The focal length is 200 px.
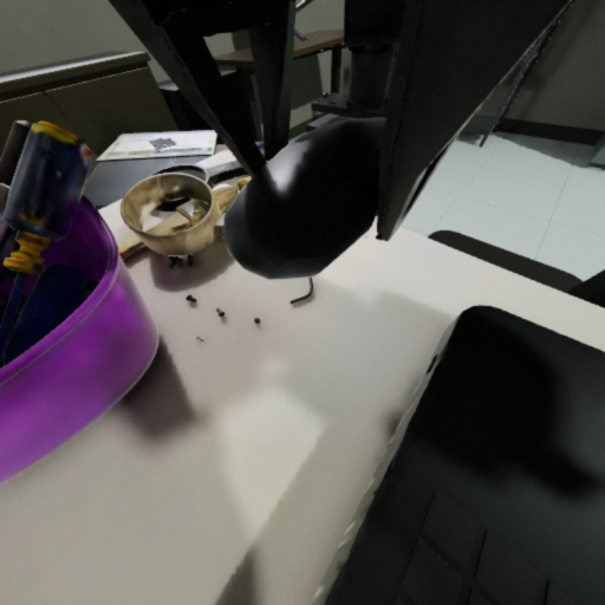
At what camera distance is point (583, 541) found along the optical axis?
7.3 cm

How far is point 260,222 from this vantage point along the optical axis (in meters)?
0.075

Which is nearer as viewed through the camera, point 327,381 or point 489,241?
point 327,381

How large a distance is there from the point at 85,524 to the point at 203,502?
0.067 metres

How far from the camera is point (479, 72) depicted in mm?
31

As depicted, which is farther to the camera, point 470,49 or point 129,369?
point 129,369

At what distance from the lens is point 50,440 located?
0.115m

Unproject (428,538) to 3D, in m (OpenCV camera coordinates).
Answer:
(0.048, 0.090, 0.077)

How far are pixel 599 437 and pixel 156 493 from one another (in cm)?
22.3

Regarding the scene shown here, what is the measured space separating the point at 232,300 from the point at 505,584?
8.05 inches

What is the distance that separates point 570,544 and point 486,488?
0.026 m

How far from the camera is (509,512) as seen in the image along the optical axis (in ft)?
0.257

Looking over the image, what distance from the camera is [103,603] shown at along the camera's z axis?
0.319 feet

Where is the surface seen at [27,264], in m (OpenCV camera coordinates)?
(-0.146, -0.020, 0.107)

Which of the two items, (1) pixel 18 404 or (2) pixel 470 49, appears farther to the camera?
(1) pixel 18 404

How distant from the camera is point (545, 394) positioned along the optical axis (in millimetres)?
98

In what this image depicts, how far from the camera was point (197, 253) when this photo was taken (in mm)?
222

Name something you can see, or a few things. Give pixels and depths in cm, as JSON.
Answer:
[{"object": "flat white rectangular sheet", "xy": [124, 145], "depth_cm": 51.3}, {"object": "blue yellow screwdriver", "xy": [46, 182], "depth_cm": 10.7}]
